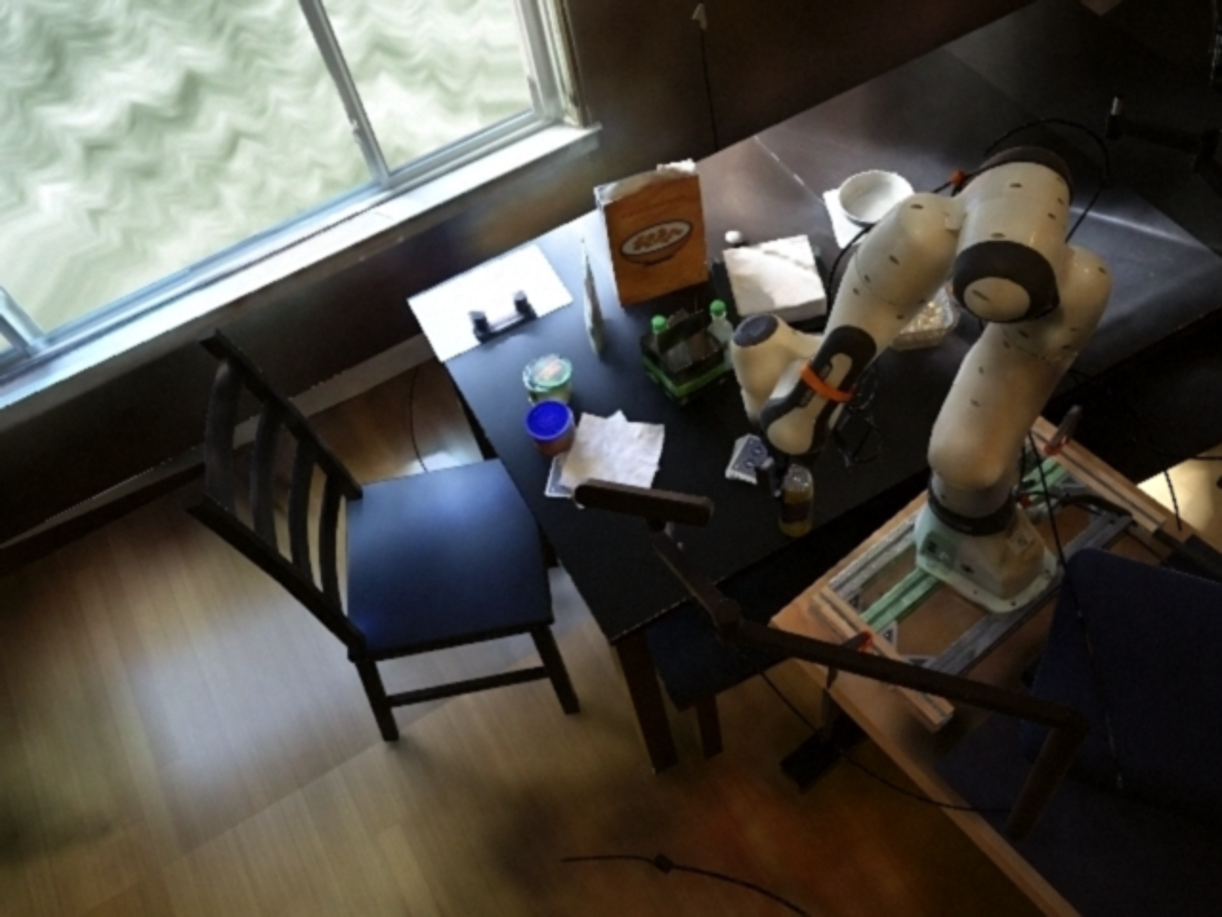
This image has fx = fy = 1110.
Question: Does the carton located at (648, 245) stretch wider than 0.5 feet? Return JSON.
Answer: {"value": true}

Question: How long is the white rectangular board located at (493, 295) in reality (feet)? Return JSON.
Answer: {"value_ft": 1}

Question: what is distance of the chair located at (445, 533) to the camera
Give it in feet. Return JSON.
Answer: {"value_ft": 8}

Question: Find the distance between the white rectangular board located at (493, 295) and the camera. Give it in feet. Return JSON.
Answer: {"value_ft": 8}

